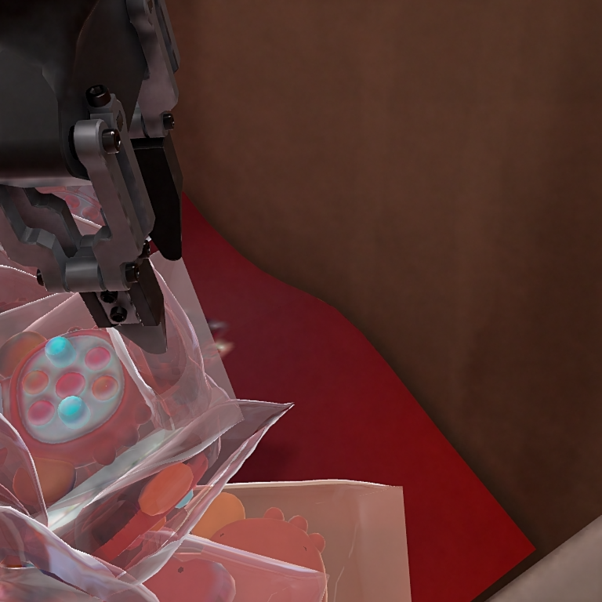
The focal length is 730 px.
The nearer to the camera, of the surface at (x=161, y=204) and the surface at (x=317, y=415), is the surface at (x=161, y=204).
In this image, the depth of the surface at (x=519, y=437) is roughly 18 in.
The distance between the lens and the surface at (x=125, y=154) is 7 in.
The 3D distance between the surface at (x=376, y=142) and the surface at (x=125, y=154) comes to 12 in.
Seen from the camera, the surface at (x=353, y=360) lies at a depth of 22 in.
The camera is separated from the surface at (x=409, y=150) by 17 in.
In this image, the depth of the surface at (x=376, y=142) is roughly 18 in.
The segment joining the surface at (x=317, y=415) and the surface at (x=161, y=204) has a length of 11 in.
